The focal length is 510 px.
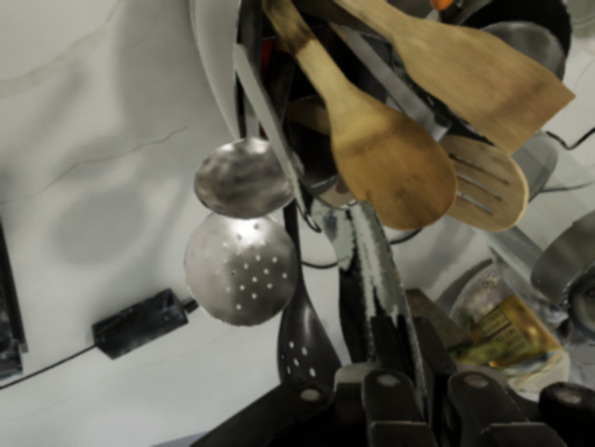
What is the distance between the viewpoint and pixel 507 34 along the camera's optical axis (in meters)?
0.311

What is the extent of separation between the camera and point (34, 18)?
0.400 m

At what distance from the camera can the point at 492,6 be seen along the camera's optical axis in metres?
0.552

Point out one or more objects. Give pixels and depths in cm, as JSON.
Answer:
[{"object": "wooden spoon", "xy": [373, 149], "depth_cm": 31.1}, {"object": "black power adapter", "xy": [158, 310], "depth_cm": 64.2}, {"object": "wooden spatula", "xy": [501, 105], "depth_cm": 27.3}, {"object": "slotted wooden turner", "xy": [516, 179], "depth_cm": 31.2}, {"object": "steel skimmer", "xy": [216, 298], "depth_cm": 35.0}]

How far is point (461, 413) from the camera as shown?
11.1cm

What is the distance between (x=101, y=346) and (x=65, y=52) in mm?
367

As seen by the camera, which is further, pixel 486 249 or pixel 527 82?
pixel 486 249

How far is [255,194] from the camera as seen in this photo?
32.8 cm

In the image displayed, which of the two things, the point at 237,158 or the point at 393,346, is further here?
the point at 237,158

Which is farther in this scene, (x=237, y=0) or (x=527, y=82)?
(x=237, y=0)

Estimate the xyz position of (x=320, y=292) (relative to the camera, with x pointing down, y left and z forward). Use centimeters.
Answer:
(10.8, -3.6, 80.2)

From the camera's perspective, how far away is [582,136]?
0.790 metres

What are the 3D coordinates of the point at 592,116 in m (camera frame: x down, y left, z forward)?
(-0.160, -0.443, 0.770)

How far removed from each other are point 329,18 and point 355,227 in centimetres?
22.1

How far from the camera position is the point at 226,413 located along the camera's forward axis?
0.946 m

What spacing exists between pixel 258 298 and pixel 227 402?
24.54 inches

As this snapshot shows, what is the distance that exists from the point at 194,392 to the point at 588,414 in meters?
0.822

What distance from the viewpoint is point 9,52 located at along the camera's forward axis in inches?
16.15
